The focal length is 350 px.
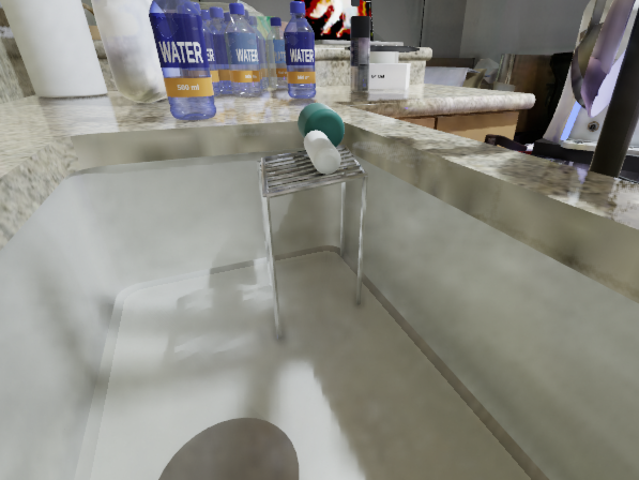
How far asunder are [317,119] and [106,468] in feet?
1.281

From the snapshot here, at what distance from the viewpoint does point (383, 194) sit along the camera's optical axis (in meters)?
0.427

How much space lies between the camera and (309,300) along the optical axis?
48.2 cm

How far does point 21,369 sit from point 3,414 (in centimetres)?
3.6

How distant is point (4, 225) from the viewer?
0.884 ft

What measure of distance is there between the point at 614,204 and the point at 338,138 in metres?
0.306

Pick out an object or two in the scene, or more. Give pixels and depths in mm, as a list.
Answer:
- blue capped water bottle (181,18): 453 mm
- metal rack (355,175): 373 mm
- white paper roll (54,36): 777 mm

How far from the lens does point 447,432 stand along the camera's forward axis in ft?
0.980

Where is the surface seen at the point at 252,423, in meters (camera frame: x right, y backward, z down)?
(-0.059, -0.320, 0.166)

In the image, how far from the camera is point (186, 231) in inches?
20.61

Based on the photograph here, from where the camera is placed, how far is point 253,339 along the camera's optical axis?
42.0 cm

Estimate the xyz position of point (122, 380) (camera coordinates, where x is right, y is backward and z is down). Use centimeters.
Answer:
(-20.0, -37.6, 14.5)

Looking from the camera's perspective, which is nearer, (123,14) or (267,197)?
(267,197)

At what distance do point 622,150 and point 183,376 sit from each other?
51.9 cm

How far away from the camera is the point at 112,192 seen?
1.541 feet

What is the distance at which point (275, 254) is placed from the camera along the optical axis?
58.2 centimetres

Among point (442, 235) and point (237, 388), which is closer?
point (442, 235)

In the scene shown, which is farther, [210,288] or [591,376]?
[210,288]
